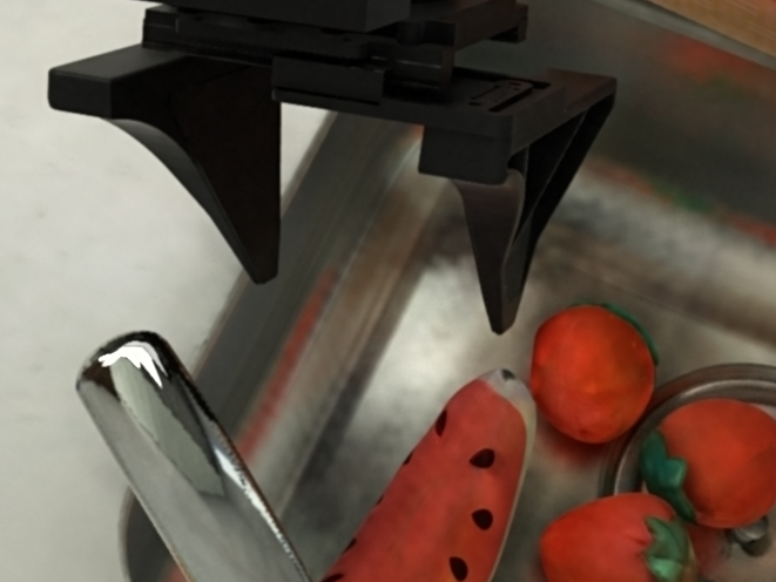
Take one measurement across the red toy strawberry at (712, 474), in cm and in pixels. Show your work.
Actual size ≈ 4.9 cm
Opposite edges: (712, 399), (712, 526)
Apparent size = 526 − 399 = 127 px
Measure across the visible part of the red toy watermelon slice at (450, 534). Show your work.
Actual size ≈ 5.0 cm
Opposite edges: (386, 488), (496, 566)
Apparent size = √((496 − 386)² + (566 − 488)²) = 135 px
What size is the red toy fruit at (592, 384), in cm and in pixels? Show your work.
Actual size ≈ 5.5 cm
Opposite edges: (586, 442), (601, 304)
Apparent size = √((601 − 586)² + (442 − 304)²) = 139 px
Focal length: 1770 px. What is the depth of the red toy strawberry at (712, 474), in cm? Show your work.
Distance from the camera = focal length × actual size / apparent size = 1770 × 4.9 / 127 = 68.3 cm
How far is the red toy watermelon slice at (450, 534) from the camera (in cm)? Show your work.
Distance from the camera = focal length × actual size / apparent size = 1770 × 5.0 / 135 = 65.6 cm
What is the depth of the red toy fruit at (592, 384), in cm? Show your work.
Distance from the camera = focal length × actual size / apparent size = 1770 × 5.5 / 139 = 70.0 cm
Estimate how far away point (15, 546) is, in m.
0.552
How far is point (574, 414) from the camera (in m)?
0.675
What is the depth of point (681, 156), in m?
0.699
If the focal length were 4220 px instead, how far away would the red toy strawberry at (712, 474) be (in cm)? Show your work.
Distance from the camera = focal length × actual size / apparent size = 4220 × 4.9 / 127 = 162.8 cm
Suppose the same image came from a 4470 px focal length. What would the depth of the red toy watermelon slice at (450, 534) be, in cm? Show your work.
Distance from the camera = focal length × actual size / apparent size = 4470 × 5.0 / 135 = 165.6 cm
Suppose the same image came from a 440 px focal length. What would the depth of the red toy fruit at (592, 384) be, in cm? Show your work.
Distance from the camera = focal length × actual size / apparent size = 440 × 5.5 / 139 = 17.4 cm
